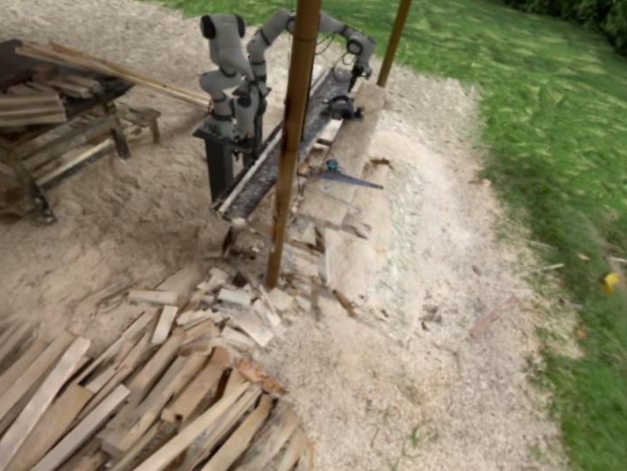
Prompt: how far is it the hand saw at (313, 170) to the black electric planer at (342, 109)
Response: Approx. 0.71 metres

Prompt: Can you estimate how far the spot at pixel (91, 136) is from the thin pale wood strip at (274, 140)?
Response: Approx. 1.28 metres

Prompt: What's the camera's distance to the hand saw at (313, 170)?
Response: Approx. 2.06 metres

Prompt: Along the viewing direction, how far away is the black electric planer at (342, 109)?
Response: Approx. 2.49 metres

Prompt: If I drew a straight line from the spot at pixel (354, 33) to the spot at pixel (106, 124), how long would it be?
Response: Approx. 1.82 metres

